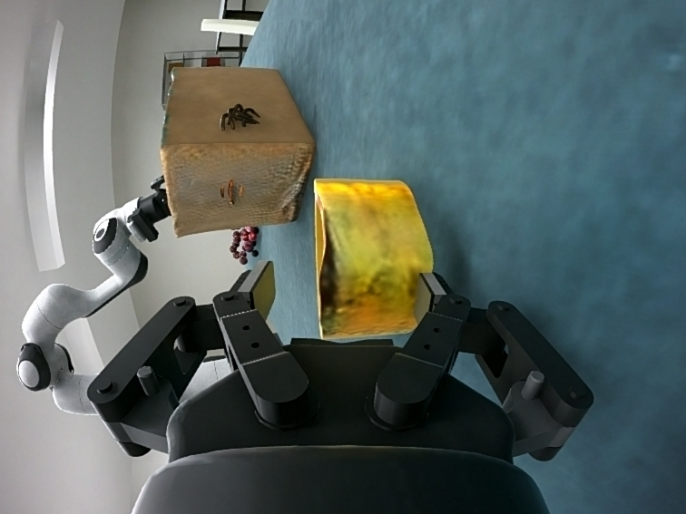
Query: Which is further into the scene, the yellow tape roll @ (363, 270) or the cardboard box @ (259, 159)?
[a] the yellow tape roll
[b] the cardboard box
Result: b
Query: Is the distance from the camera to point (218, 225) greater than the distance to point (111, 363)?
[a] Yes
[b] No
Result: a
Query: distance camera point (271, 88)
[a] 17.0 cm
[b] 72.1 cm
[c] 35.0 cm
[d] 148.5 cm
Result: c
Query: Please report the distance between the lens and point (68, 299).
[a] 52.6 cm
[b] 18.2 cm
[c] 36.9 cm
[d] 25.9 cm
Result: a
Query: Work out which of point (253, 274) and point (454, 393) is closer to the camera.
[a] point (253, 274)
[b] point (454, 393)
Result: b
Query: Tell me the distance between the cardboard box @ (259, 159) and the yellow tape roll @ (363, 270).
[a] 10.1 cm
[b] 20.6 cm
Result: b
